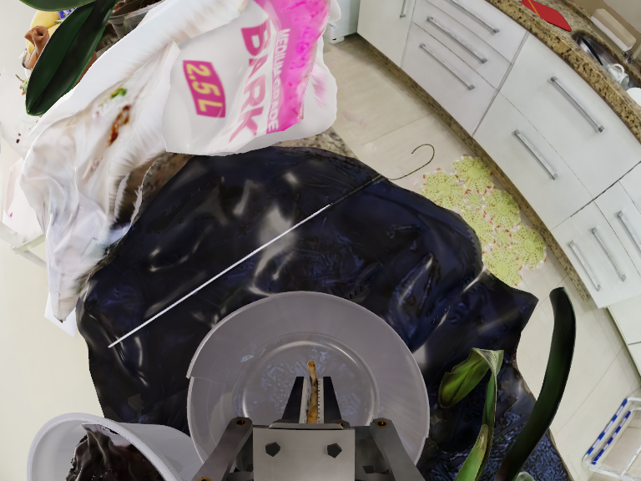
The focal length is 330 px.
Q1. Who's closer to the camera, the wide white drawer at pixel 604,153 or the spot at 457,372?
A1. spot at 457,372

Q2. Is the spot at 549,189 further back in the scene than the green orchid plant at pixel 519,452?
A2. yes

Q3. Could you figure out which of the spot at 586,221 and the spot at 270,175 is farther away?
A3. spot at 586,221

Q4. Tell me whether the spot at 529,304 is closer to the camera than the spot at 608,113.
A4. yes

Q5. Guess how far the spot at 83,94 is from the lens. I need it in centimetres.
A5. 15.9

